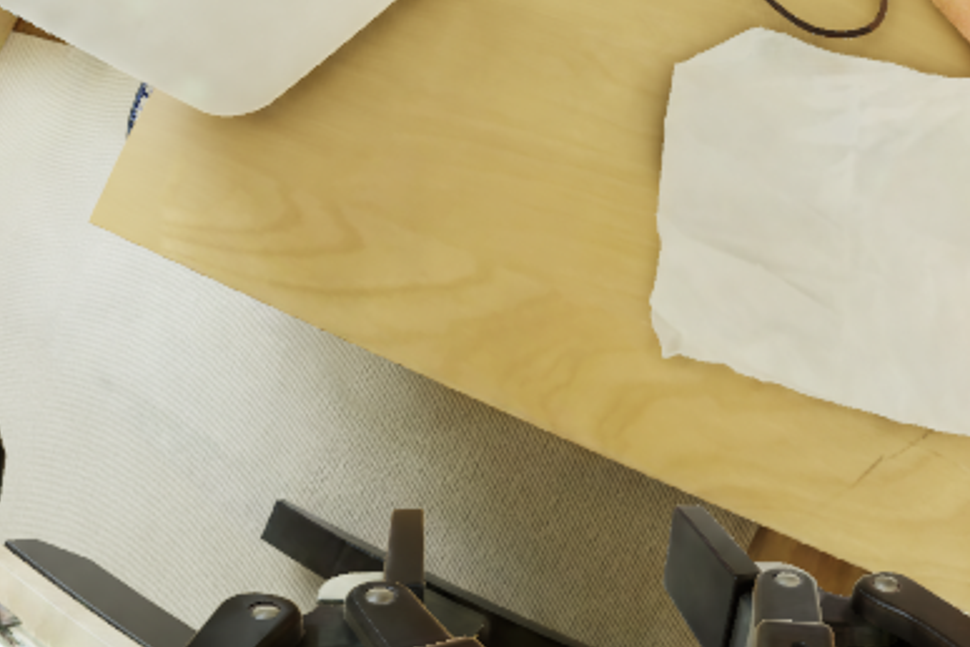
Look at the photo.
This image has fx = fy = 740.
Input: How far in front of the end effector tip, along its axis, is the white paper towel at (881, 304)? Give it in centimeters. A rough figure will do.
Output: The axial distance from the jaws to the white paper towel at (881, 304) is 16 cm.
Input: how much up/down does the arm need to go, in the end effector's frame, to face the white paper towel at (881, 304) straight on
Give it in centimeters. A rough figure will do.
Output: The up/down move of the end effector in its own frame that lines it up with the white paper towel at (881, 304) is 4 cm up.
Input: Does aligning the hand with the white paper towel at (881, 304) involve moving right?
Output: Yes
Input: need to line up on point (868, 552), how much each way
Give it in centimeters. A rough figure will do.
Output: To point right at point (868, 552), I need to shift 19 cm right and 8 cm down.
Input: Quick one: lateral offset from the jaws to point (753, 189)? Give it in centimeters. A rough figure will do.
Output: To line the gripper up with point (753, 189), it needs to move 14 cm right.
